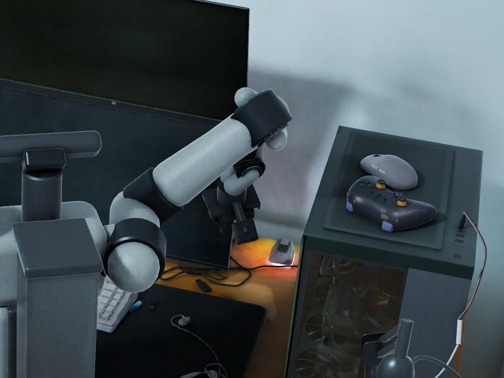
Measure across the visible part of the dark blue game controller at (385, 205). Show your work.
Physical size: about 13.6 cm
Endpoints: (350, 187), (421, 224)
Apparent size = sqrt((421 - 350)^2 + (224 - 187)^2) = 80 px
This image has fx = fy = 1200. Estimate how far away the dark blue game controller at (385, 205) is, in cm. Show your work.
Depth = focal length * physical size / apparent size = 1200 * 13.6 / 80 = 204.0 cm
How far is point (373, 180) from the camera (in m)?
2.098
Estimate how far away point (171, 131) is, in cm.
243.8
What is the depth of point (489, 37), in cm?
243.5
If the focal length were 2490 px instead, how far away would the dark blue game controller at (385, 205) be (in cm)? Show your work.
Depth = focal length * physical size / apparent size = 2490 * 13.6 / 80 = 423.3 cm
